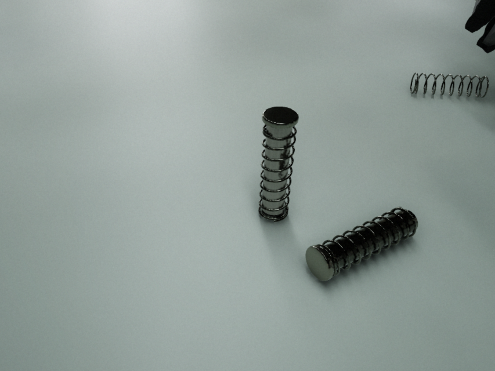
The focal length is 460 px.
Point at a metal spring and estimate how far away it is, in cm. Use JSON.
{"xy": [281, 218], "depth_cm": 23.9}
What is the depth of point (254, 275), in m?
0.212
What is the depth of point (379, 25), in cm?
46.6
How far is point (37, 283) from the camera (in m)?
0.210
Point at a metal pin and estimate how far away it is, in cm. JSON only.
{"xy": [317, 266], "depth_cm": 20.5}
